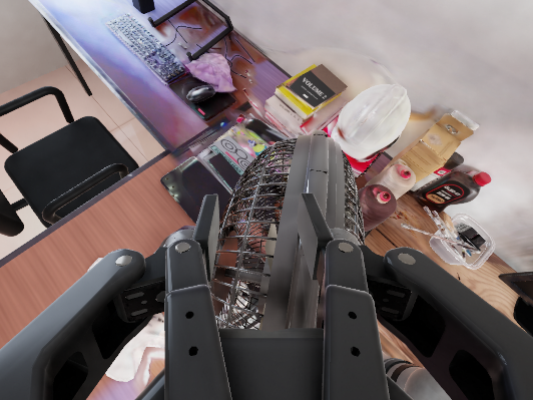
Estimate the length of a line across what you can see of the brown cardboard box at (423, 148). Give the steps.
Physical span ≈ 13.0 cm
Opposite edges: (415, 139), (439, 167)
Span in the image = √((439 − 415)² + (167 − 139)²) = 37 px
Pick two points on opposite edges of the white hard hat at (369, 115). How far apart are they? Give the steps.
Physical span ≈ 21.3 cm
Opposite edges: (355, 96), (392, 145)
Span in the image = √((392 − 355)² + (145 − 96)²) = 61 px
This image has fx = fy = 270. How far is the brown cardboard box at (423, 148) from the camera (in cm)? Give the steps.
Depth = focal length × physical span / span in the image = 270 × 13.0 / 37 = 94.9 cm
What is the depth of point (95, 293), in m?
0.076
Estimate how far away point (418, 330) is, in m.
0.089
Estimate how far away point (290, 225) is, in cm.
23.1
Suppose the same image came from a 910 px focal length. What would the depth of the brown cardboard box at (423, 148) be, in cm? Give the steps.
Depth = focal length × physical span / span in the image = 910 × 13.0 / 37 = 319.7 cm
